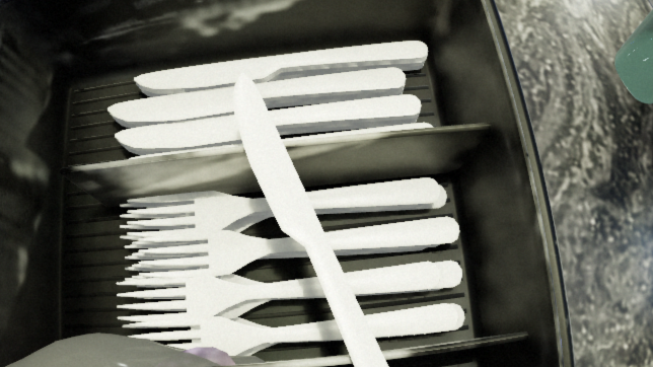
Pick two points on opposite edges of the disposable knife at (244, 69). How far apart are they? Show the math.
Physical size ≈ 15.4 cm
Endpoints: (138, 84), (425, 45)
Size in the image = √((425 - 138)² + (84 - 45)²) = 290 px
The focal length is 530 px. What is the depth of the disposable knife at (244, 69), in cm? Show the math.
Distance from the camera = focal length · physical size / size in the image = 530 · 15.4 / 290 = 28.1 cm
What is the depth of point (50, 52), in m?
0.269
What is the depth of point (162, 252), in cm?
24.8
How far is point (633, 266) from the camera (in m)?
0.240
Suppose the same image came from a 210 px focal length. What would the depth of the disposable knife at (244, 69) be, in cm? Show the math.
Distance from the camera = focal length · physical size / size in the image = 210 · 15.4 / 290 = 11.2 cm
